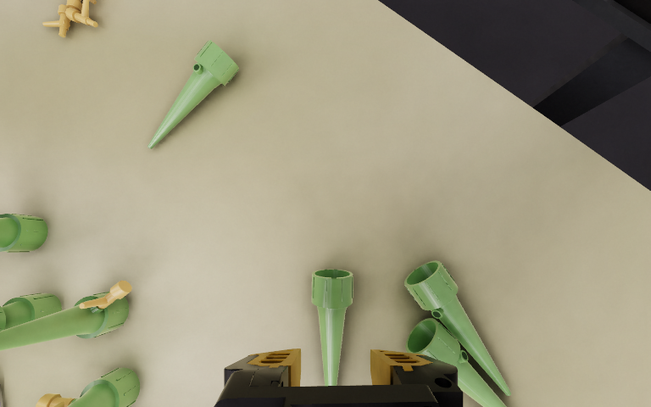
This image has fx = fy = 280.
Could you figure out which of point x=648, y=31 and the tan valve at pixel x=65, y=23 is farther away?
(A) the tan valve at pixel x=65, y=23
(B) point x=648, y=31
(A) the tan valve at pixel x=65, y=23
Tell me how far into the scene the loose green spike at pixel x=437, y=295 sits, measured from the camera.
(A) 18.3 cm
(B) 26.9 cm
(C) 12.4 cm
(A) 18.3 cm
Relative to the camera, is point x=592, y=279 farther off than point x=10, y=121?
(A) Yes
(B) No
(B) No
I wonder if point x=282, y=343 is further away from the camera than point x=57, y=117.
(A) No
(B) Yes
(A) No
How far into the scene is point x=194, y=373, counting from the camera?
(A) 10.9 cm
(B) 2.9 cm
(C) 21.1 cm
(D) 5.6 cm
(C) 21.1 cm
